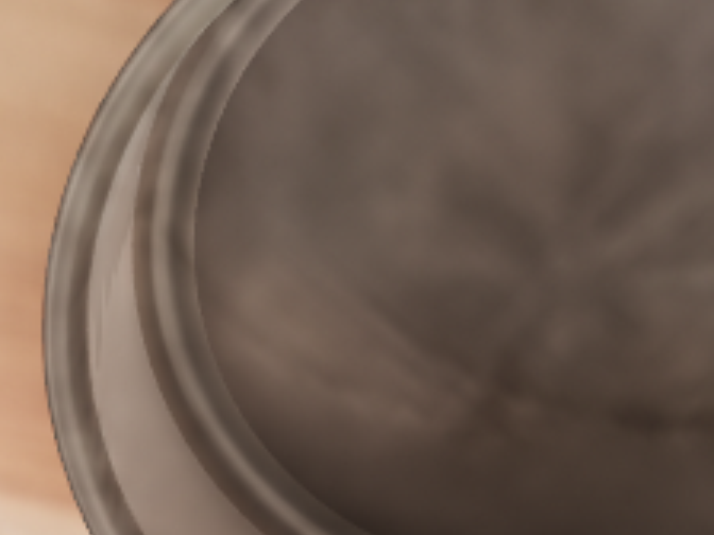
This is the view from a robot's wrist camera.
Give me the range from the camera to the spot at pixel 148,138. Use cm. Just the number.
17.7
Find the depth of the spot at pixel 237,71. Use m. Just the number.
0.177
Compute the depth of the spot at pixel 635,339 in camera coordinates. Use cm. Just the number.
18.7
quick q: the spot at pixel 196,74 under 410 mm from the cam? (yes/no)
Yes.
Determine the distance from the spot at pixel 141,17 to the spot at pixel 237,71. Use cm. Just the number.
1.1
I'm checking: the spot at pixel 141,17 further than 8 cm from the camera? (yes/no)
Yes.
